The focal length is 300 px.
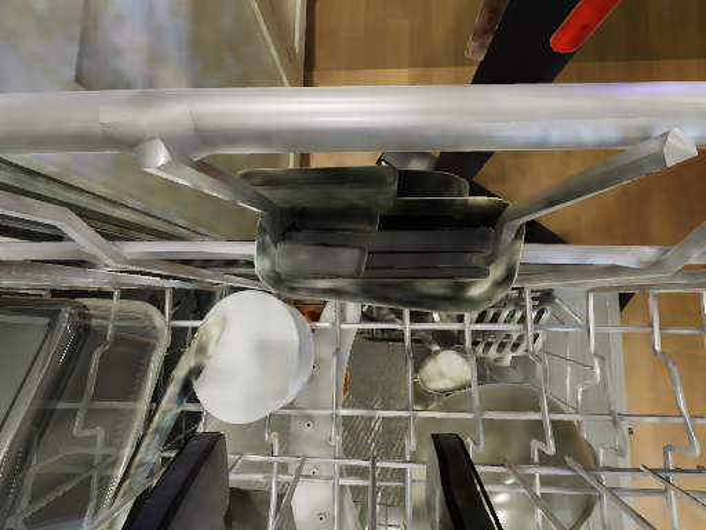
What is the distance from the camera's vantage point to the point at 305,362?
173mm

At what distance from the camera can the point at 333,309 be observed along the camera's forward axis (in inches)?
9.20

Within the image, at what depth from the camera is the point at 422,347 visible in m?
0.59

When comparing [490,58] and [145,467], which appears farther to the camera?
[490,58]

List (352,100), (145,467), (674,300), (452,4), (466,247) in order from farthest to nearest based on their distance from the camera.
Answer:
(452,4), (674,300), (145,467), (466,247), (352,100)

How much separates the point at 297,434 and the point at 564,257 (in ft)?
0.74

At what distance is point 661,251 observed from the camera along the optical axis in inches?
2.65

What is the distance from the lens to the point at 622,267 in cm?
7.7

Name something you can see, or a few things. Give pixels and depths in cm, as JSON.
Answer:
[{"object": "small white ramekin", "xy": [258, 326], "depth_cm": 17.4}, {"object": "dishwasher rack", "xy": [378, 242], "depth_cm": 6.1}]

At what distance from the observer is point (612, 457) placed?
1.715 ft

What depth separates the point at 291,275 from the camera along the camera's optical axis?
0.205 feet

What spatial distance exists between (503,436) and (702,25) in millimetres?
1223

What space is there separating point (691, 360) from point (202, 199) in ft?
3.58

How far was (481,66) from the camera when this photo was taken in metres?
0.36

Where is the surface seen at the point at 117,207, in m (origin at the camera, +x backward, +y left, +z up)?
(-0.238, 0.184, 0.045)

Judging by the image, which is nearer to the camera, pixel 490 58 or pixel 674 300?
pixel 490 58

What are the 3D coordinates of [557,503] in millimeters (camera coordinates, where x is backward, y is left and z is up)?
(-282, -191, -222)

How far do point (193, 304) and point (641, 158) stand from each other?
2.507 ft
